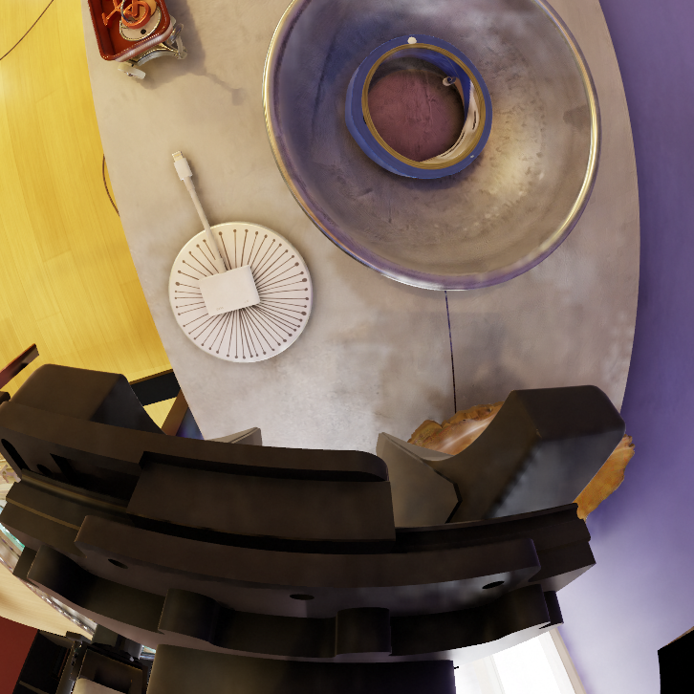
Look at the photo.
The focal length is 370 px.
The distance from the camera to the blue masking tape at (425, 50) comes out to 0.171 m.
The distance from the camera to the surface at (90, 109) minus the distance to the white adapter at (236, 290) comes out to 0.494 m.
In the real scene, the red bicycle key fob at (135, 8) and the white adapter at (236, 290) are separated by 0.208 m, point to point.
Taking depth into account, the blue masking tape at (425, 50) and the surface at (317, 260) are 0.160 m apart.
